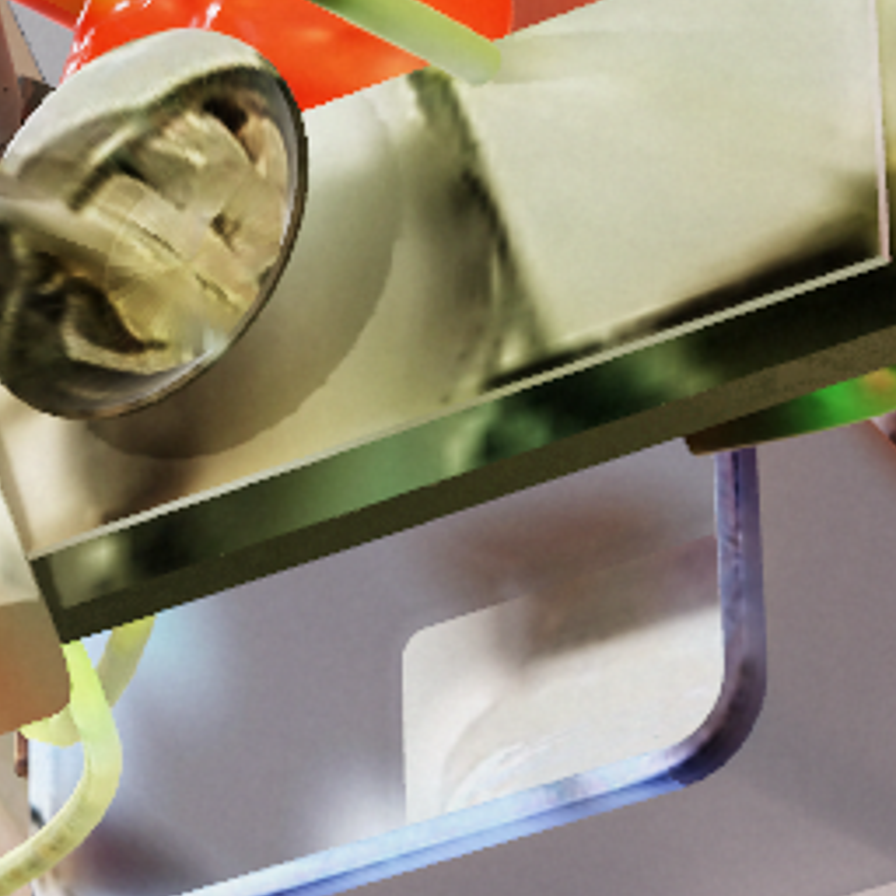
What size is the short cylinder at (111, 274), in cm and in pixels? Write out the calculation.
Actual span: about 18.9 cm
Edge pixels: (43, 412), (230, 38)
Span in pixels = sqrt((230 - 43)^2 + (412 - 38)^2) = 418 px
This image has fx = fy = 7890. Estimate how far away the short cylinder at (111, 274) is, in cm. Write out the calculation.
Depth = focal length * actual span / span in pixels = 7890 * 18.9 / 418 = 356.7 cm
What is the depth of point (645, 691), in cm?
469.9
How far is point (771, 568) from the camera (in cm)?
437.6
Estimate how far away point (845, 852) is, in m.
4.495
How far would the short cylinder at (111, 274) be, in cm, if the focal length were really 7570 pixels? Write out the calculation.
Depth = focal length * actual span / span in pixels = 7570 * 18.9 / 418 = 342.3 cm
